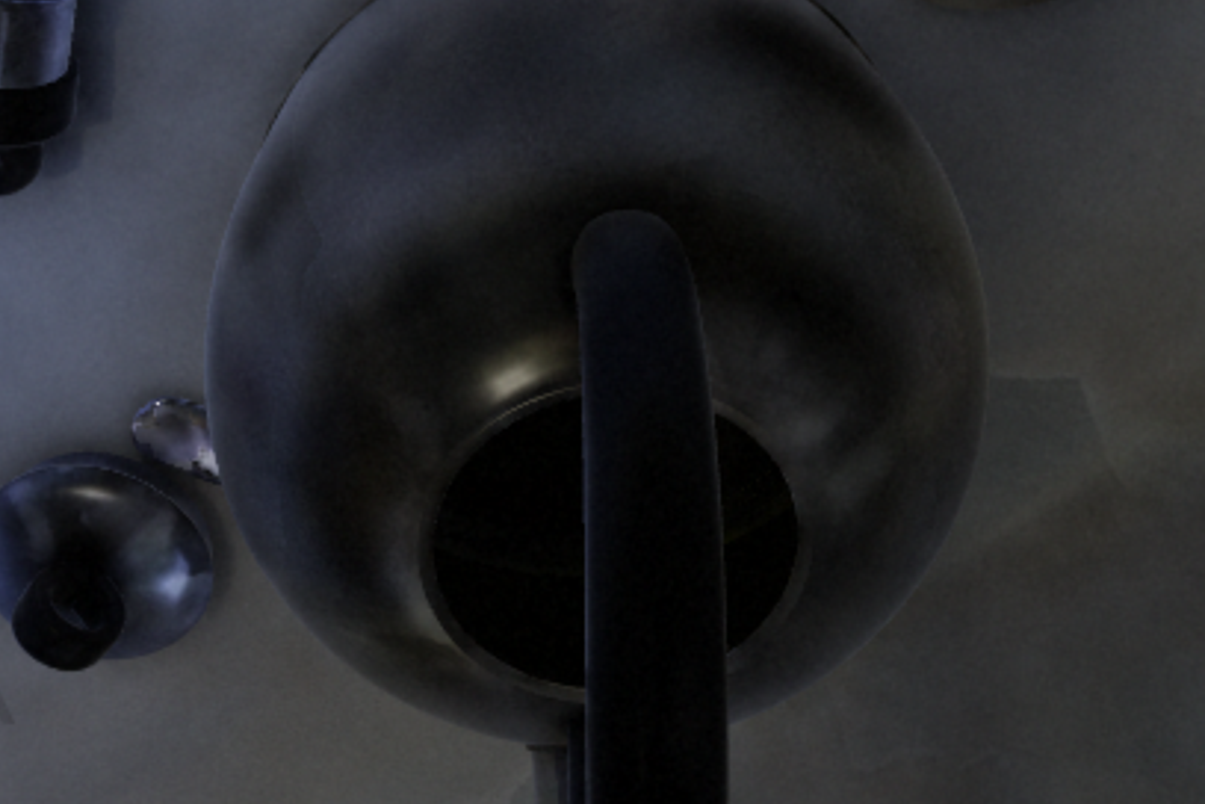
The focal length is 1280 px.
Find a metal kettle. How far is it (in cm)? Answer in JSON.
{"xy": [725, 255], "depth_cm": 23.3}
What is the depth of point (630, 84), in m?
0.241
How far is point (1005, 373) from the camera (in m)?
0.398
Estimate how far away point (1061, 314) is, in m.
0.388
